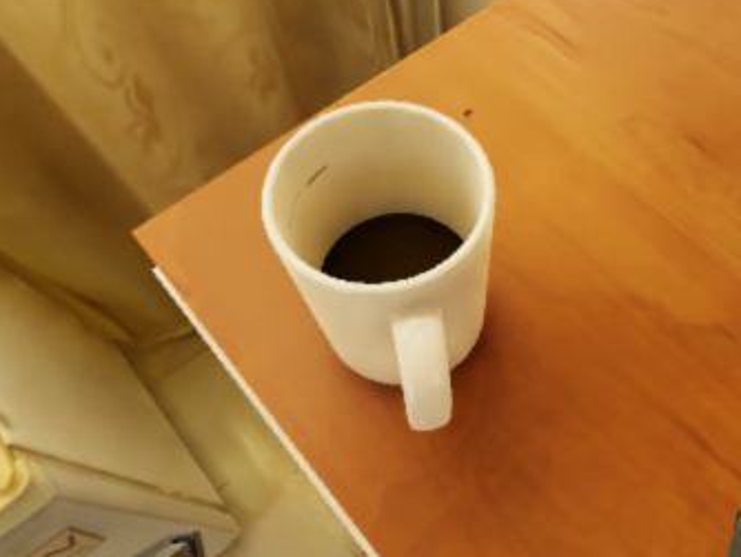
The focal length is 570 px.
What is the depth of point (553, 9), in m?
0.373
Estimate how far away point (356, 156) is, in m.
0.232
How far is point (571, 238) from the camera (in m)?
0.306
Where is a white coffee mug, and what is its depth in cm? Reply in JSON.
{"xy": [371, 191], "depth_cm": 25.5}
